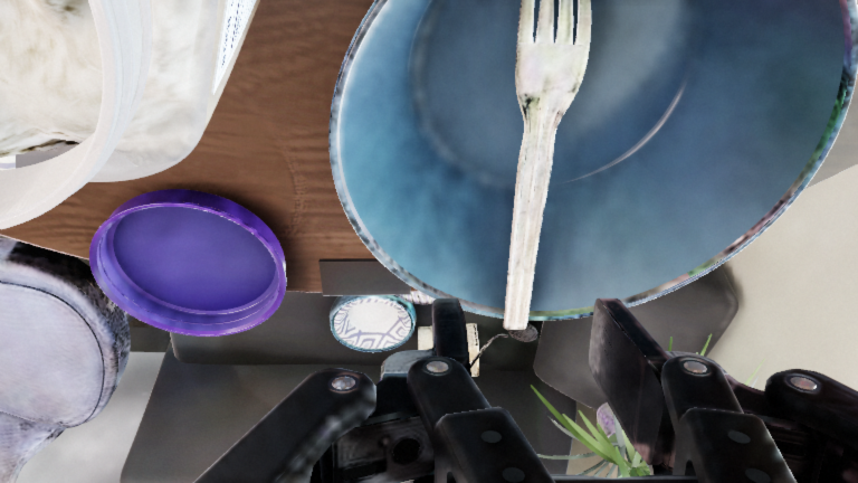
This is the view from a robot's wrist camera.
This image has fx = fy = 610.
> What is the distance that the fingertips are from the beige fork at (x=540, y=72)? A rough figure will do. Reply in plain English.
The gap is 0.10 meters.
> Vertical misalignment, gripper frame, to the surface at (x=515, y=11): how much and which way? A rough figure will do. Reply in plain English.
0.09 meters up relative to the gripper axis.
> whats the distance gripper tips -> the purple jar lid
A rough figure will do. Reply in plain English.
About 0.21 meters.
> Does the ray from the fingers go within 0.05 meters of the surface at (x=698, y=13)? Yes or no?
no
